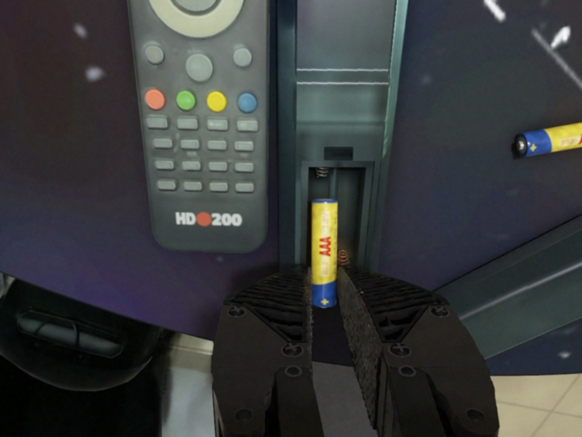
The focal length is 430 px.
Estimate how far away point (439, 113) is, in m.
0.184
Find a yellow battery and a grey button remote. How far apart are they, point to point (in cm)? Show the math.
Yellow battery: pixel (320, 281), depth ≈ 17.1 cm
Grey button remote: pixel (195, 108), depth ≈ 15.8 cm
Difference in the image plane ≈ 8.1 cm
Depth difference = 17.1 - 15.8 = 1.3 cm
Distance = sqrt(difference in the image plane^2 + depth difference^2) = sqrt(8.1^2 + 1.3^2) = 8.2 cm
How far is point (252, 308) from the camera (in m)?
0.126
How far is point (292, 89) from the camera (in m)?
0.158
